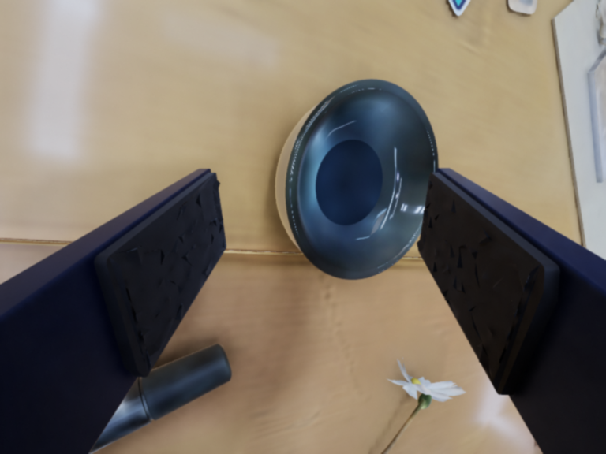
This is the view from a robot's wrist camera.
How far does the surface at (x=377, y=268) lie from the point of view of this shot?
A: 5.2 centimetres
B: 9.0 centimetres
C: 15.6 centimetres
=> C
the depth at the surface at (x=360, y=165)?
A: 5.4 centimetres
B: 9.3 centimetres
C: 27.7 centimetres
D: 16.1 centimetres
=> D
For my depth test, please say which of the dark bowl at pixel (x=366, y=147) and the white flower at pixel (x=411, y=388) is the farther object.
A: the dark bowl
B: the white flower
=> B
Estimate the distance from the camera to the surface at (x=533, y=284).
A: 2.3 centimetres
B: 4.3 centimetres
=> B
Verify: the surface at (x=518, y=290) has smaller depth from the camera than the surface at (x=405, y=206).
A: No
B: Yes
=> B
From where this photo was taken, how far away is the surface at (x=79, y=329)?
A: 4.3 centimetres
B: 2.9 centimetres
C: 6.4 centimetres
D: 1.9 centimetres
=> A
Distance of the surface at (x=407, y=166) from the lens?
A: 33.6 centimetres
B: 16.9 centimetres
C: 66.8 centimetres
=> B
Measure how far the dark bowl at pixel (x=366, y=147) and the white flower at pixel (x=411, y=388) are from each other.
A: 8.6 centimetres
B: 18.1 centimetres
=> B
